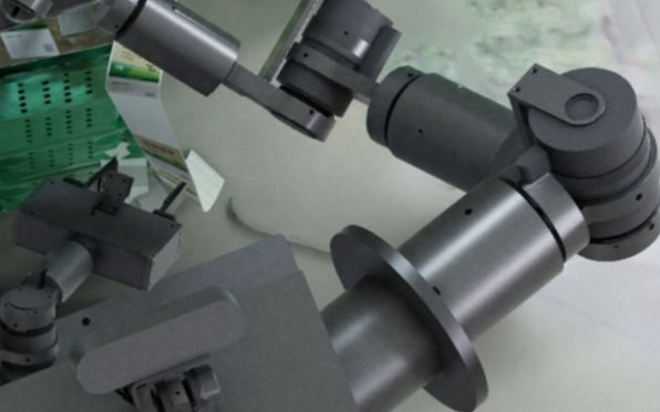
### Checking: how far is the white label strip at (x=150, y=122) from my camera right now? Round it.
Roughly 4.4 metres.

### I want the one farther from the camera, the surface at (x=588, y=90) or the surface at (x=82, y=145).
I'd go with the surface at (x=82, y=145).

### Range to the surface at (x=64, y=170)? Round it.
It's about 5.0 metres away.

